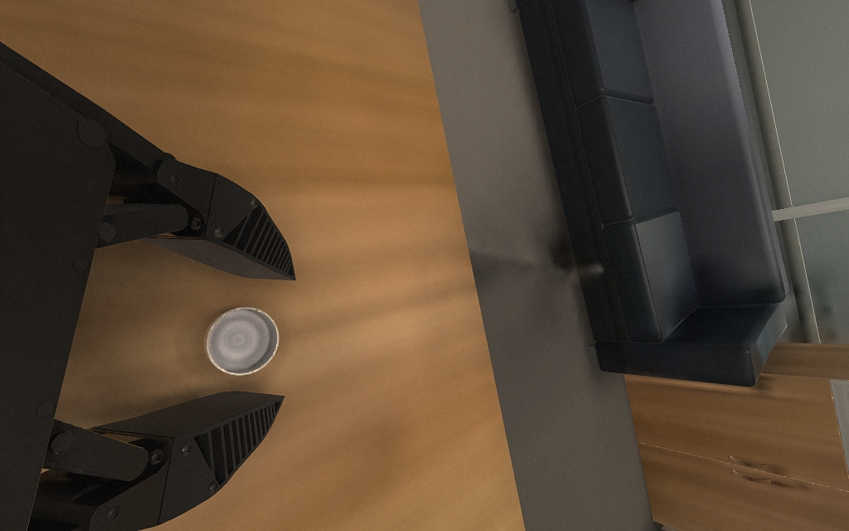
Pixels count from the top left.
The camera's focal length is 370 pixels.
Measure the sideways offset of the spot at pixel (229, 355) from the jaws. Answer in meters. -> Close to 0.022 m left.
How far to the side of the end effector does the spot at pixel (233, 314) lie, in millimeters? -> My estimate is 22 mm left.
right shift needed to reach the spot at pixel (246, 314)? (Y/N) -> N
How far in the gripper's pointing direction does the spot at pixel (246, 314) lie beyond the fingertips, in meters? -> That'd be 0.009 m.
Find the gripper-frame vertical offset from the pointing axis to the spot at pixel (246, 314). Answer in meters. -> It's 0.010 m up in the gripper's frame.
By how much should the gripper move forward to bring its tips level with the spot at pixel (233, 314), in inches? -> 0.2 in from the fingertips.
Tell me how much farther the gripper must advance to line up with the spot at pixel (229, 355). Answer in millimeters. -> 5 mm.
